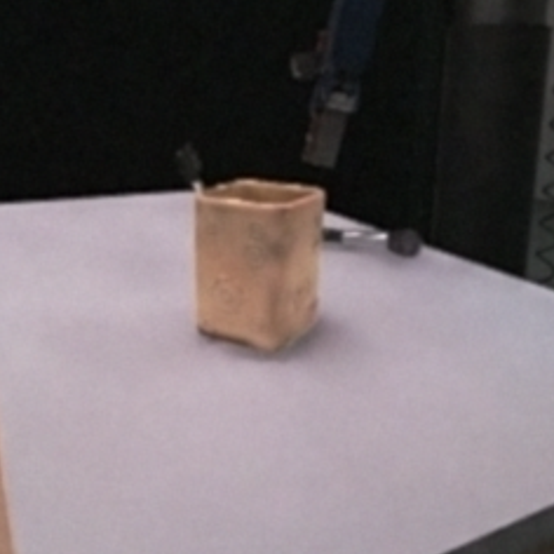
Prompt: Compare the depth of the tan square cup at 282,254 and the spot at 449,158; which is closer to the camera?
Response: The tan square cup at 282,254.

Prompt: How far off is the spot at 409,519 from whoever took this picture? A rough figure will do.
Response: 29 cm.

Prompt: How far is the thick black makeup brush at 407,250 from where the picture was taken? A rough figure will do.
Response: 69 cm.

Prompt: Compute the depth of the spot at 8,38 in camera coordinates. A rough figure will do.
Response: 157 cm.

Prompt: Is the spot at 395,430 located more distant from the camera compared to the spot at 254,19? Return a boolean.
Response: False

Prompt: Say the depth of the spot at 468,444. A rough figure will do.
Response: 35 cm.

Prompt: The spot at 50,444 closer than 20 cm to the lens? Return a boolean.
Response: False

